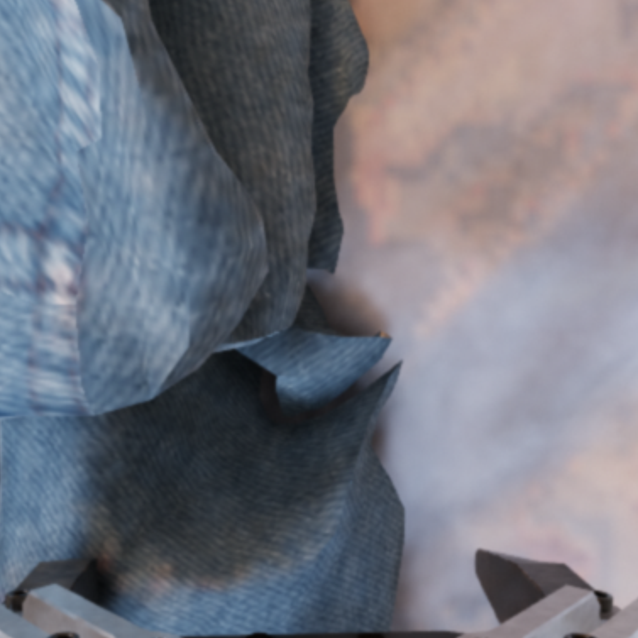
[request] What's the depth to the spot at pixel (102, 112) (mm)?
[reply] Around 132mm.
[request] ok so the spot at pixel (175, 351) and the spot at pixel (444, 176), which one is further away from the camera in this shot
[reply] The spot at pixel (444, 176).
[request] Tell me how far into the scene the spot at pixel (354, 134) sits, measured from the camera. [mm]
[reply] Around 239mm.
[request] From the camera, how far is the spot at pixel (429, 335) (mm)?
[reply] Around 218mm.
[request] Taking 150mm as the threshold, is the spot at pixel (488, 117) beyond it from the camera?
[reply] Yep.
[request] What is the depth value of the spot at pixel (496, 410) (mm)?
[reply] Around 243mm.
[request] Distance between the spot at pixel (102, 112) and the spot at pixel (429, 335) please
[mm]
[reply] Around 115mm.
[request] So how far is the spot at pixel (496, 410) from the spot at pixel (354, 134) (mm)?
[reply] Around 93mm.
